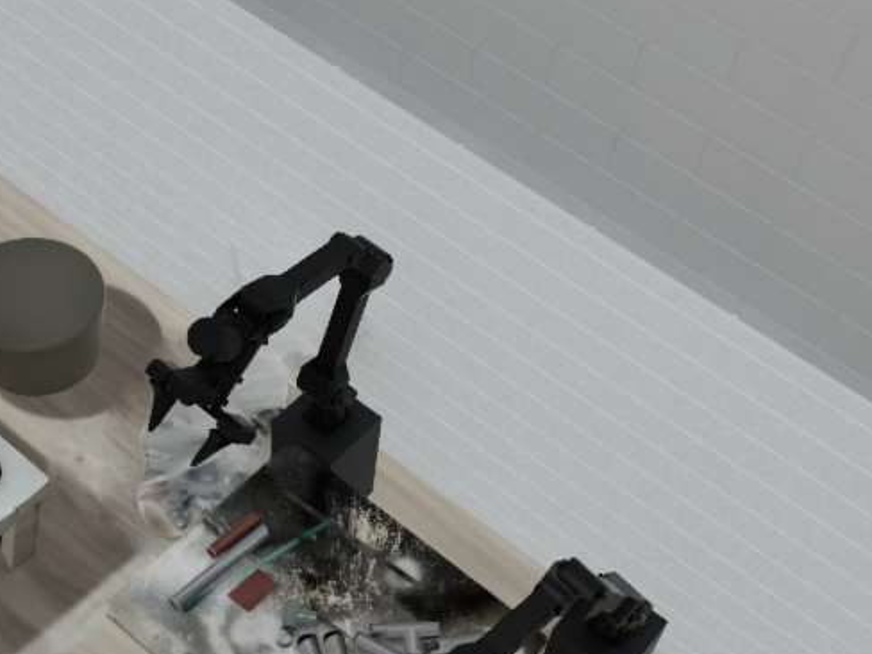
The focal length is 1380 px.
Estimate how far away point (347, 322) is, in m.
2.255
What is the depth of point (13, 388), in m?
2.700
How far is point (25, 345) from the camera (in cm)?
257.1
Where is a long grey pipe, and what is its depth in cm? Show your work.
Pixel: (254, 535)
Edge pixels: (171, 606), (267, 526)
Size in the image = sqrt((267 - 171)**2 + (606 - 526)**2) = 125 px
Real size ~ 20.4 cm
Depth = focal length * real size / size in the image = 1380 * 20.4 / 125 = 225.2 cm
